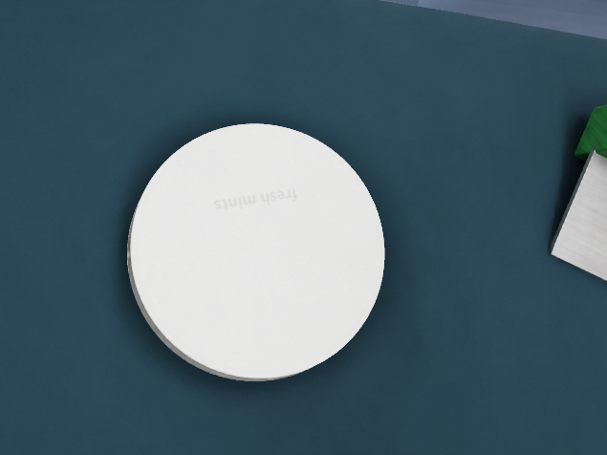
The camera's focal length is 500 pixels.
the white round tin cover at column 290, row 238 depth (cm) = 14.5
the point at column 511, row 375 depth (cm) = 18.1
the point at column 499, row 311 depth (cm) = 18.5
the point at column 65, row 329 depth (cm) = 14.7
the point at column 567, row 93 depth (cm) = 21.3
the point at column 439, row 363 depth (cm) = 17.5
